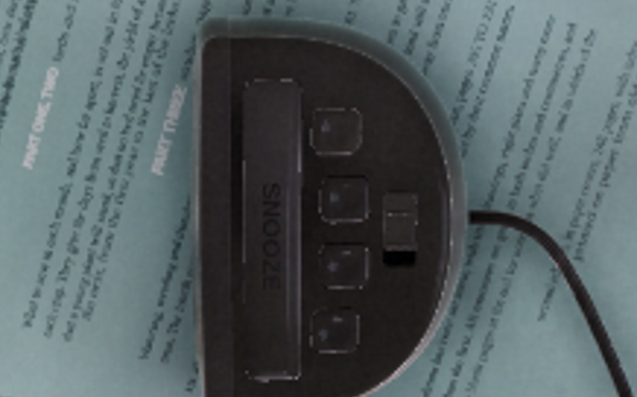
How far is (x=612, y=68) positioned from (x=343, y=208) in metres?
0.091

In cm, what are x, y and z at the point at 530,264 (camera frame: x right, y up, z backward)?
(5.7, -1.8, -30.2)

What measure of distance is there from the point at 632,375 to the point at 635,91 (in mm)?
78

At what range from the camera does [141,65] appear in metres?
0.291

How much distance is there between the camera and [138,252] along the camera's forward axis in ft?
0.977

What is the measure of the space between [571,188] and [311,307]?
0.282ft

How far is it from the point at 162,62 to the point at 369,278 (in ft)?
0.272

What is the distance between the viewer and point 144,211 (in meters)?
0.297

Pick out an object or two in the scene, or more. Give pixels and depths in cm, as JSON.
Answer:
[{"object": "black alarm clock", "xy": [308, 316], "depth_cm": 25.8}]

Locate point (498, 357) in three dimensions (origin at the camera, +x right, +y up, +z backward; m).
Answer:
(0.049, -0.044, -0.305)

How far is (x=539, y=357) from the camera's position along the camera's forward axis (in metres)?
0.306

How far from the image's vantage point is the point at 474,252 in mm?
301

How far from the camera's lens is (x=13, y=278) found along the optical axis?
0.977 ft

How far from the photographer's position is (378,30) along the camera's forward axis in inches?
11.50

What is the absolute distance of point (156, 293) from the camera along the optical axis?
0.983ft
